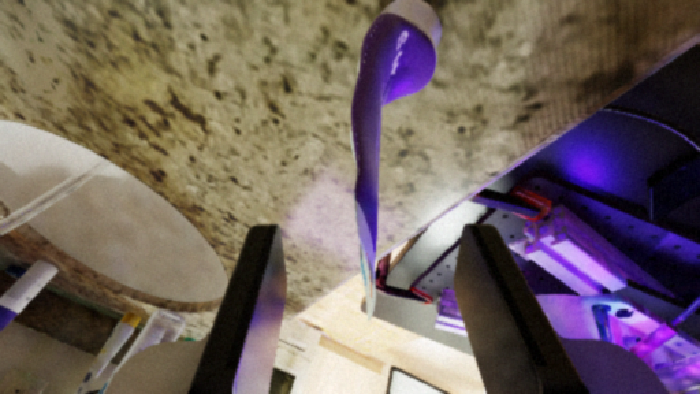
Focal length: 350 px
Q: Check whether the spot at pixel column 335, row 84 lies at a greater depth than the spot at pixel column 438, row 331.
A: no
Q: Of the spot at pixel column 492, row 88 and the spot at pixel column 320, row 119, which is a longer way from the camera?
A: spot at pixel column 320, row 119
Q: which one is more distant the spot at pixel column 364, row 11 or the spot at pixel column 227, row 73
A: spot at pixel column 227, row 73
